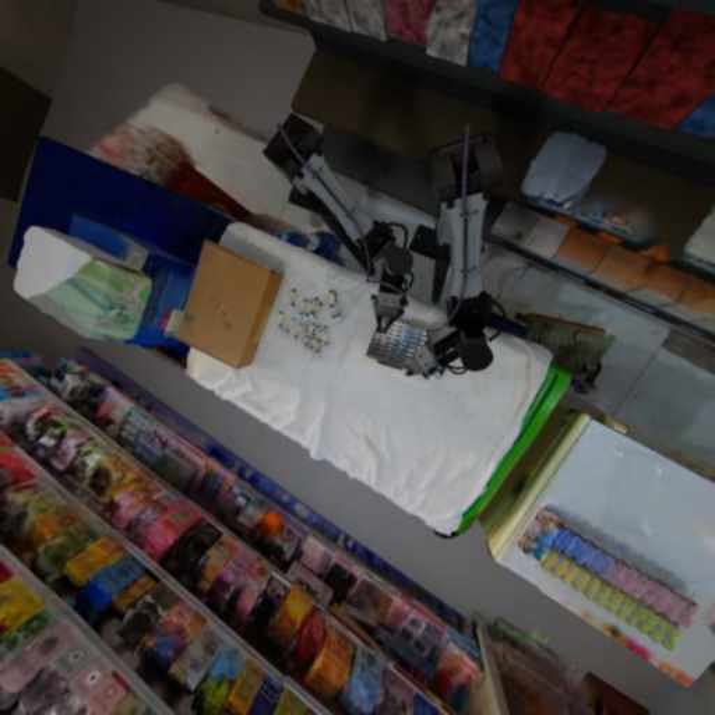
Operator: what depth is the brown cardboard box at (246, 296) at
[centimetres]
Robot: 89.1 centimetres.
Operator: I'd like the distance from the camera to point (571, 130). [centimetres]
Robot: 110.6 centimetres.
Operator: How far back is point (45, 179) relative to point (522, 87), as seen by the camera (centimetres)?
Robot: 42.2 centimetres.
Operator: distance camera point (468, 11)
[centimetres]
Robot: 81.0 centimetres.
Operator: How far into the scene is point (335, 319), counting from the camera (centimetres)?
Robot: 90.7 centimetres.
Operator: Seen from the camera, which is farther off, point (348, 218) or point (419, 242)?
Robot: Point (419, 242).
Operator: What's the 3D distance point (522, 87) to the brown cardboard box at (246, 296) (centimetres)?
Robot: 111.3 centimetres.
